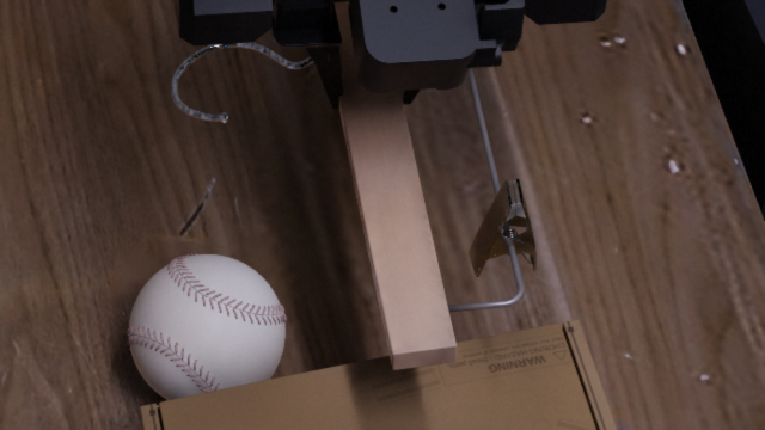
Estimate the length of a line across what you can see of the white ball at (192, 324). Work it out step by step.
Physical size ≈ 7.4 cm
Endpoints: (126, 338), (283, 305)
Size in the image = sqrt((283 - 126)^2 + (338 - 305)^2) = 160 px
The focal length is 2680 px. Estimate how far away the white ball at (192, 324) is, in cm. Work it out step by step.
Distance from the camera = focal length * physical size / size in the image = 2680 * 7.4 / 160 = 124.0 cm
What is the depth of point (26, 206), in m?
1.343
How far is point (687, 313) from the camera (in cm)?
130.2
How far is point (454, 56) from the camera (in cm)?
109.4
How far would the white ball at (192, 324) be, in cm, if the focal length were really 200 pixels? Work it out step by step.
Distance from the camera = focal length * physical size / size in the image = 200 * 7.4 / 160 = 9.2 cm
